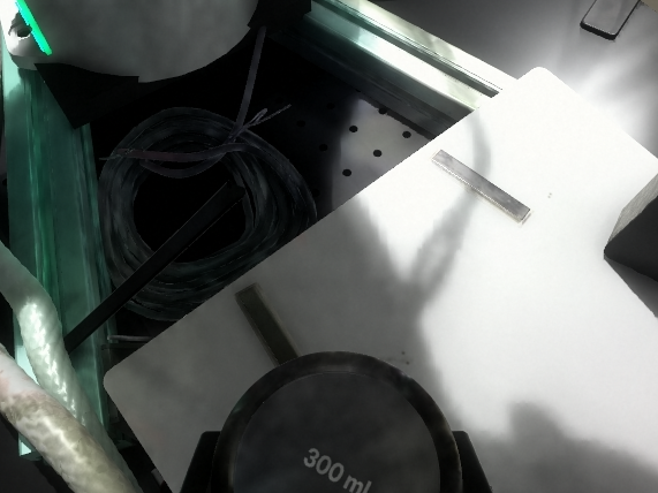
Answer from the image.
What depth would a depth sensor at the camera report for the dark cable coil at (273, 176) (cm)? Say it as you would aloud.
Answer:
Thirty-five centimetres.
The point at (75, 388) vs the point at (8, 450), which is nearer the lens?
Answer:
The point at (75, 388).
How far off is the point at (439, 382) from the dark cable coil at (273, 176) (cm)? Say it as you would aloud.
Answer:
Sixteen centimetres.
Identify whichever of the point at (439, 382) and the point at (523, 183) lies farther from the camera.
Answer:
The point at (523, 183).
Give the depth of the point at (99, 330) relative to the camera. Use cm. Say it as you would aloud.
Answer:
Twenty-nine centimetres.
